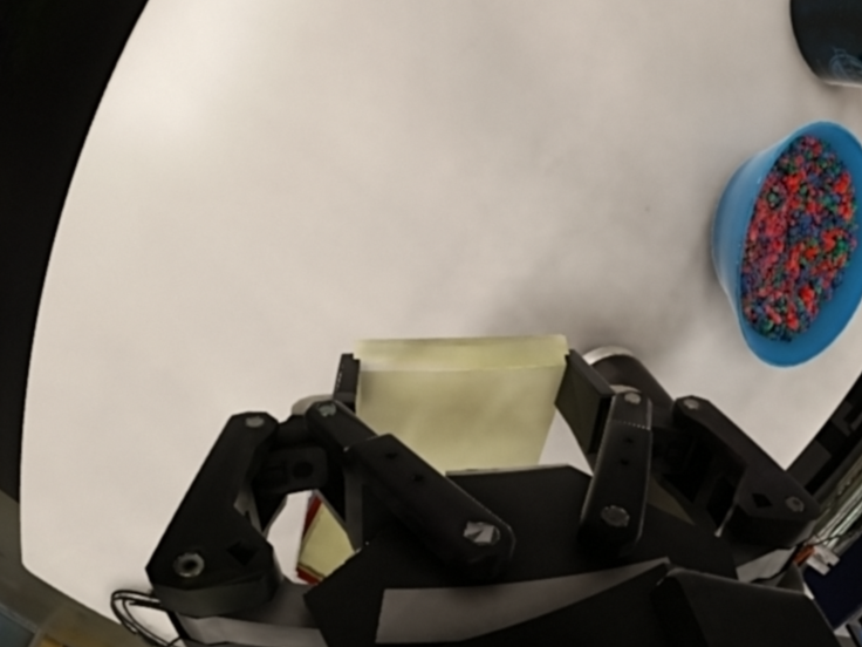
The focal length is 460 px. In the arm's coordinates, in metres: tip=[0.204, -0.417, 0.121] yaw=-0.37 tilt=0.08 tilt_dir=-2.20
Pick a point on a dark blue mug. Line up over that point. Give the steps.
Dark blue mug: pixel (823, 54)
Where the gripper would land: (429, 263)
Gap right in the picture ≈ 0.298 m
Gap up in the picture ≈ 0.186 m
Picture right, in the arm's axes = (cos(yaw), sin(yaw)) = (cos(-0.37), sin(-0.37)) = (0.932, -0.362)
Picture up, in the arm's axes = (-sin(yaw), cos(yaw)) = (0.362, 0.932)
Move = gap right × picture right + gap up × picture up = 0.298 × (0.932, -0.362) + 0.186 × (0.362, 0.932) = (0.345, 0.065) m
Target = tip + move = (0.204, -0.417) + (0.345, 0.065) = (0.549, -0.352) m
Length of the move = √(0.345² + 0.065²) = 0.351 m
Lined up before moving (within 0.02 m)? 0.351 ≥ 0.02, so no
